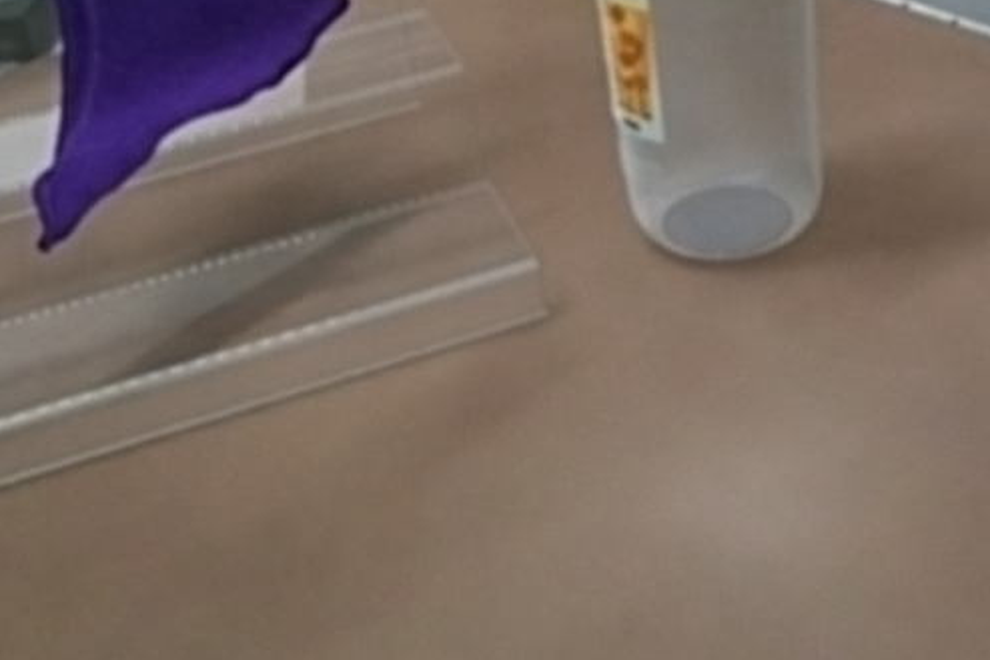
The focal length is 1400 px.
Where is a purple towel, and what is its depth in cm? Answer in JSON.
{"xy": [143, 47], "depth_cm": 67.4}
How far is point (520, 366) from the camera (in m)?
0.603
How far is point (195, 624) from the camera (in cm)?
50.0
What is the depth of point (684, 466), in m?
0.533
